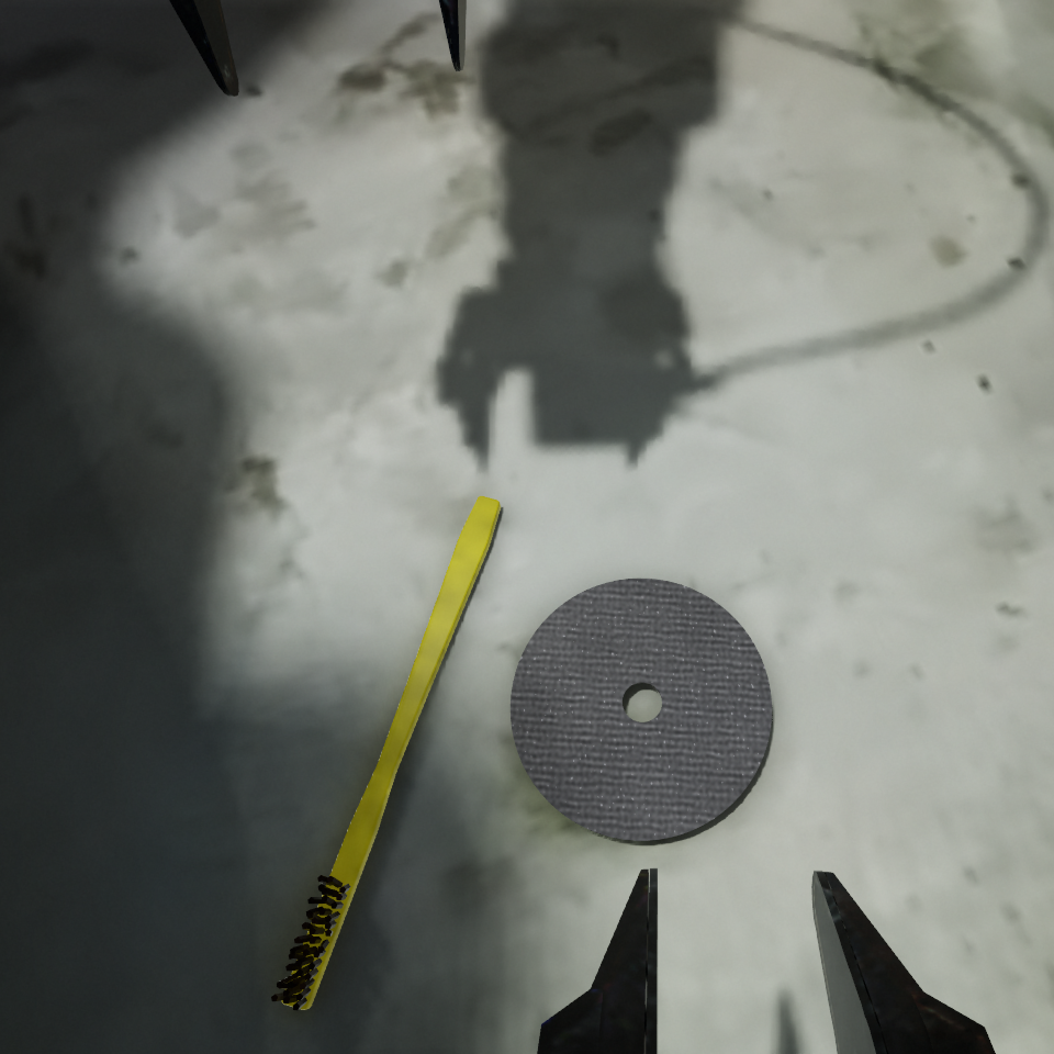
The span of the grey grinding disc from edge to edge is 10.4 cm.
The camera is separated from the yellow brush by 38.4 cm.
